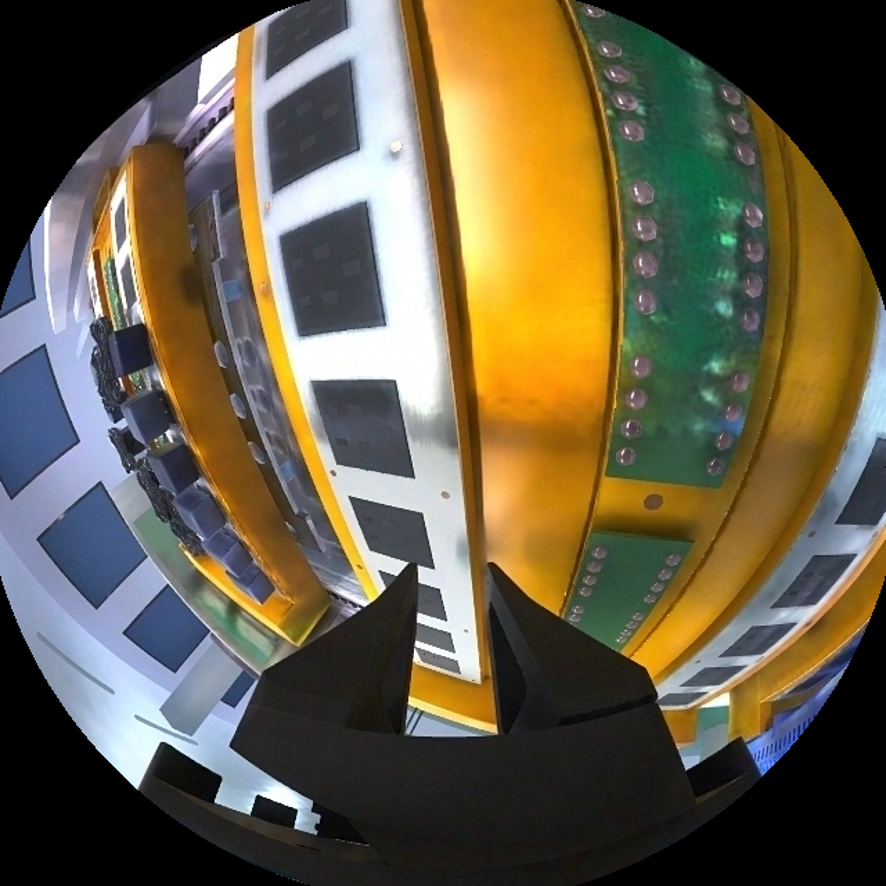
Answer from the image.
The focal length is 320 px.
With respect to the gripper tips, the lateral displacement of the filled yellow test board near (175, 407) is 22.4 centimetres left.
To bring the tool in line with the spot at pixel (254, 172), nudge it left.
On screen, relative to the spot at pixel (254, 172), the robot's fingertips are lower.
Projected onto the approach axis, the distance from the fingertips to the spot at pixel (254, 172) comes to 1.1 centimetres.
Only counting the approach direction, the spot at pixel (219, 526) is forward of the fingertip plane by 11.4 centimetres.
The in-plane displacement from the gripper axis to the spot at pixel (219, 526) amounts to 22.0 centimetres left and 7.3 centimetres down.
